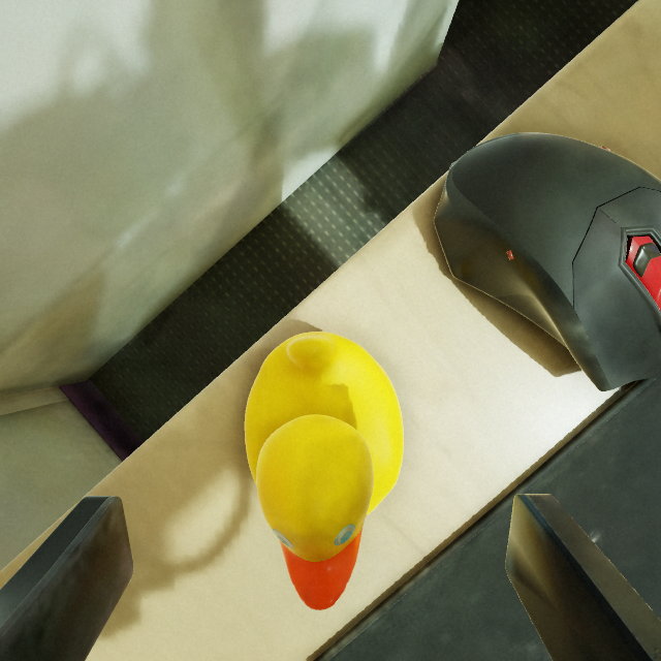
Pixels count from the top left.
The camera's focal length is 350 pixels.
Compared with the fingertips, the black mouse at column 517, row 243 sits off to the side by 3 inches to the right.
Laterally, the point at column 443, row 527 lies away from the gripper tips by 2 inches to the right.
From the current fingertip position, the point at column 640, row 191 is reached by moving 4 inches to the right, 3 inches up and 2 inches forward.
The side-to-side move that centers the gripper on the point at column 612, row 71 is 5 inches to the right.
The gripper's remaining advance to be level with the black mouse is 2 inches.
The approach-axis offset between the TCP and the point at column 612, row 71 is 4 inches.
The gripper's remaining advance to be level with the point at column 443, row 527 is 2 inches.
